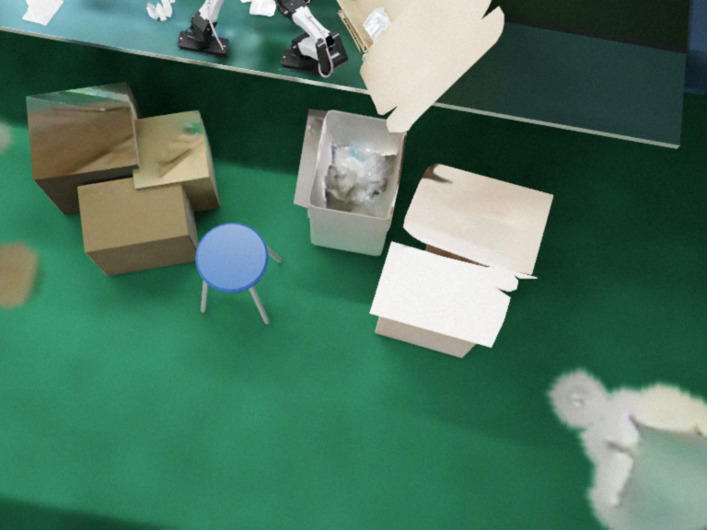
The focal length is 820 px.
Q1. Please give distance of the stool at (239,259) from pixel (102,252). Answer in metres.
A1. Around 0.61 metres

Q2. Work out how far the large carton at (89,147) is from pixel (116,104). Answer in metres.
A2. Around 0.23 metres

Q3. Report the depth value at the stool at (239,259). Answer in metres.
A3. Around 3.40 metres

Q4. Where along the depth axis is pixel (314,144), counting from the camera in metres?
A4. Around 3.49 metres

